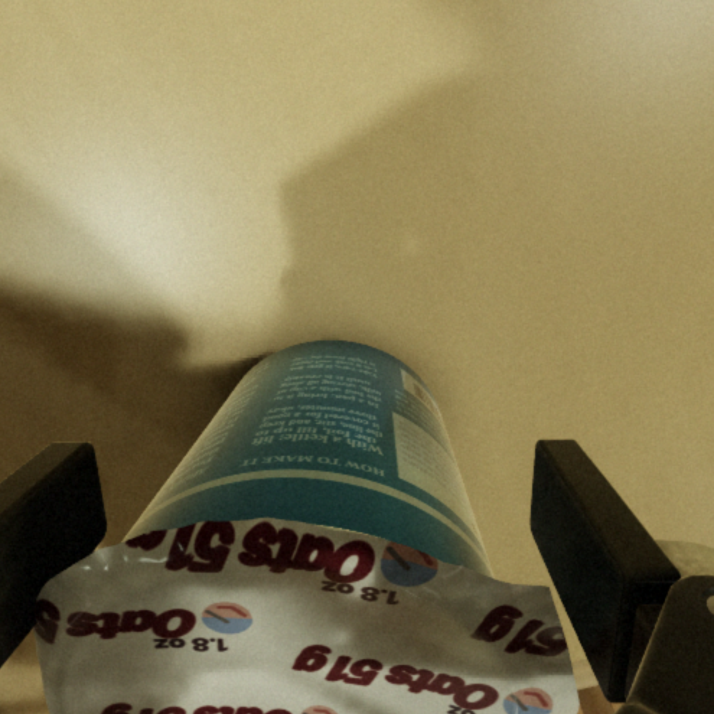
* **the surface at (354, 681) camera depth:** 93 millimeters.
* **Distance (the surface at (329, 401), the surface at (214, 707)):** 61 millimeters.
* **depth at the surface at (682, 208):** 127 millimeters.
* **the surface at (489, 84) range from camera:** 116 millimeters.
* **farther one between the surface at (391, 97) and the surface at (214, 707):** The surface at (391, 97).
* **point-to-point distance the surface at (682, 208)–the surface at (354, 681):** 135 millimeters.
